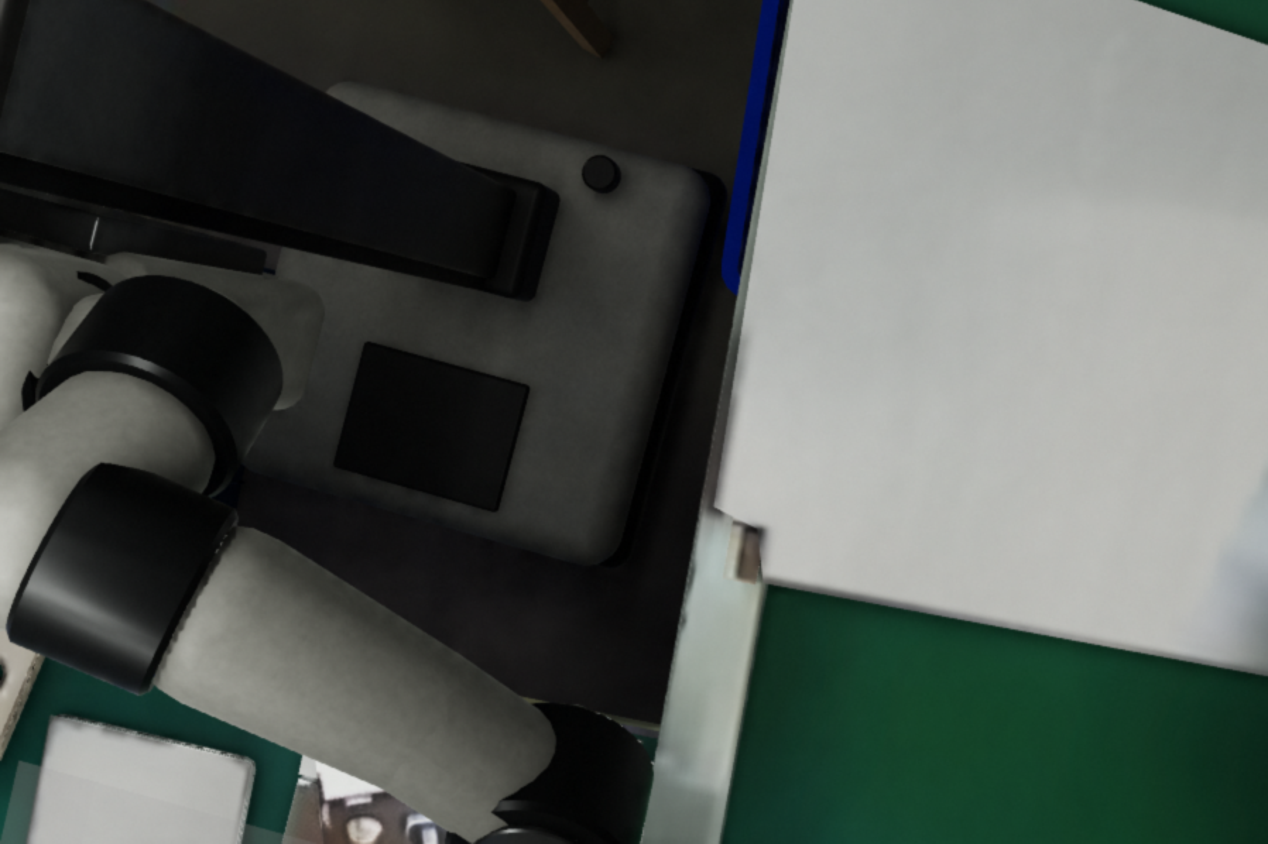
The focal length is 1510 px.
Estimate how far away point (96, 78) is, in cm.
77.5
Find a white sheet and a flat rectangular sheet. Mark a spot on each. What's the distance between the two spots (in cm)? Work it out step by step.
White sheet: pixel (1014, 249), depth ≈ 106.8 cm
Flat rectangular sheet: pixel (144, 768), depth ≈ 115.6 cm
Gap across the image ≈ 75.9 cm
Depth gap = 115.6 − 106.8 = 8.8 cm
Distance = √(gap across the image² + depth gap²) = √(75.9² + 8.8²) = 76.4 cm
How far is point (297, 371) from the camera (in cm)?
105.4
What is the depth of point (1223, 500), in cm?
105.8
